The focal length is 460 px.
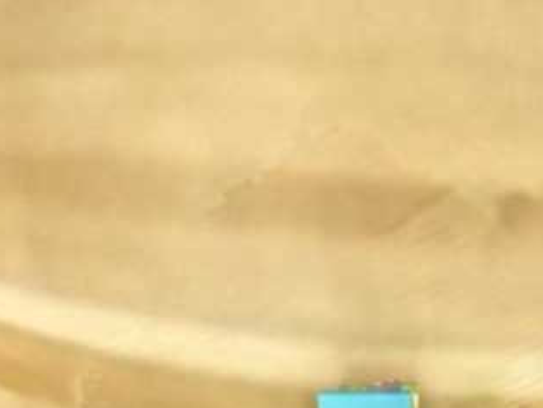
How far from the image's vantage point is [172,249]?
0.755 feet

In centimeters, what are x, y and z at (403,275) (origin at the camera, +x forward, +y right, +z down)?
(20.4, 6.0, 3.3)

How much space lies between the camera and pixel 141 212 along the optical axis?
232 millimetres

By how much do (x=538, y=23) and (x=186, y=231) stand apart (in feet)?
0.642

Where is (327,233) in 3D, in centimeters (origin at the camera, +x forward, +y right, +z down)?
(21.0, 2.5, 1.3)

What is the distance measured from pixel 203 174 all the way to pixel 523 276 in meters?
0.159

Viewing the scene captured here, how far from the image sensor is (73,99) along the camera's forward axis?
0.236 metres

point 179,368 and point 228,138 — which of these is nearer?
point 228,138

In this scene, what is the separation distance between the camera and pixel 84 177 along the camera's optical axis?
23.9cm

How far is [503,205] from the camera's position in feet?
0.620

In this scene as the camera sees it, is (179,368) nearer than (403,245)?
No

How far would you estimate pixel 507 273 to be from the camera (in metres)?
0.192

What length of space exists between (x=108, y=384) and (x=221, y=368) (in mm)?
78

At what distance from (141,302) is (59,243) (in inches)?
2.38

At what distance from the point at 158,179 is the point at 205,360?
0.311ft

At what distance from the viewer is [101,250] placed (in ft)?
0.791

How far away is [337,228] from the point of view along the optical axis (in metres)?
0.209

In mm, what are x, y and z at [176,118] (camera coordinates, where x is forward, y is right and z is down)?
(222, -48, -41)

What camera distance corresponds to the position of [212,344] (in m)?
0.231
